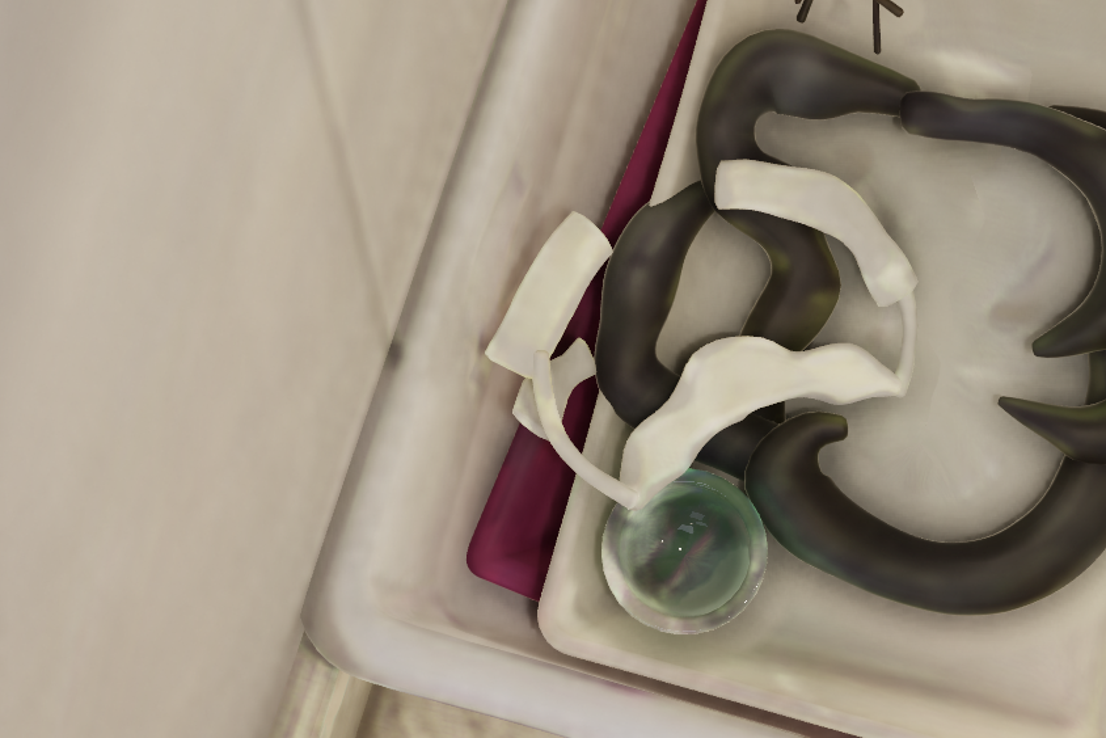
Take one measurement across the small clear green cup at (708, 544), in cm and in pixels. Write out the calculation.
Actual span ≈ 3.5 cm
Endpoints: (612, 591), (761, 519)
Span in pixels = sqrt((761 - 612)^2 + (591 - 519)^2) = 165 px
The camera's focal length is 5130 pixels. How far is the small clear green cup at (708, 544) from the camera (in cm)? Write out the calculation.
Distance from the camera = focal length * actual span / span in pixels = 5130 * 3.5 / 165 = 108.8 cm
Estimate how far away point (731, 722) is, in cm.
103.7
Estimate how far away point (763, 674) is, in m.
1.082
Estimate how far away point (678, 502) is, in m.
1.087
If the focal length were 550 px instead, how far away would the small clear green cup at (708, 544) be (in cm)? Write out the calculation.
Distance from the camera = focal length * actual span / span in pixels = 550 * 3.5 / 165 = 11.7 cm
